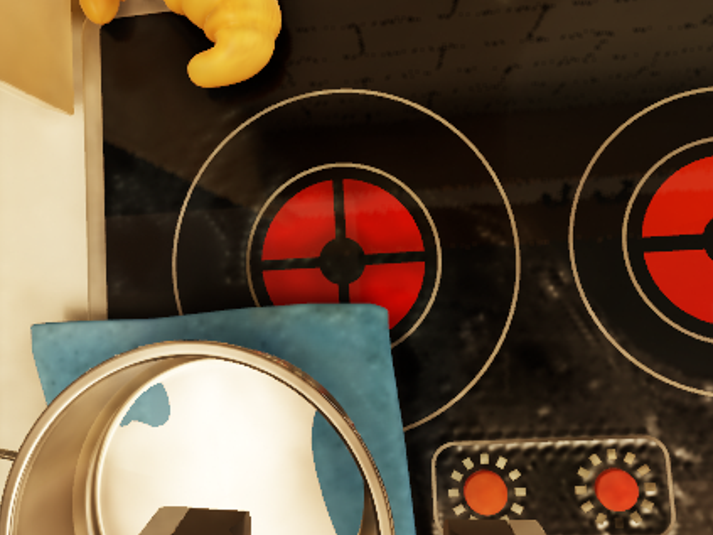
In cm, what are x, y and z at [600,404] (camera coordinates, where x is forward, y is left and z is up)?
(14.5, -7.1, -4.0)

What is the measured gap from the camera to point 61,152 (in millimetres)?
160

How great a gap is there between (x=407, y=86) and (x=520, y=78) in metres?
0.034

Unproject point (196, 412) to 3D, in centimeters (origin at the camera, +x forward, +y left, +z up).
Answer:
(14.6, 4.8, -4.3)

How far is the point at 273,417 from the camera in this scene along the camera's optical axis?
144 mm

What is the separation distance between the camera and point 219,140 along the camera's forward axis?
0.500 ft

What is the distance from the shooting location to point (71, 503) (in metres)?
0.142

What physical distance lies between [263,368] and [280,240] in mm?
47

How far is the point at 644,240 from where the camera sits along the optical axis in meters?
0.145

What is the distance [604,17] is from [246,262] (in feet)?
0.433

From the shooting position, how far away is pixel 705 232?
0.144 m

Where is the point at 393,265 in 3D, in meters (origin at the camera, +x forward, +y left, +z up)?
(0.149, -0.011, 0.001)

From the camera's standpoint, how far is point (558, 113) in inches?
5.77

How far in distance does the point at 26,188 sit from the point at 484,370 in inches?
6.34

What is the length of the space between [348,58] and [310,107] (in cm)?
1.9

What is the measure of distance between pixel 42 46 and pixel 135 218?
6.0 cm

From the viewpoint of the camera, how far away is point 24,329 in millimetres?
160

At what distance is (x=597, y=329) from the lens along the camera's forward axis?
5.72 inches

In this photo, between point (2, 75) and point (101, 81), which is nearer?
point (2, 75)
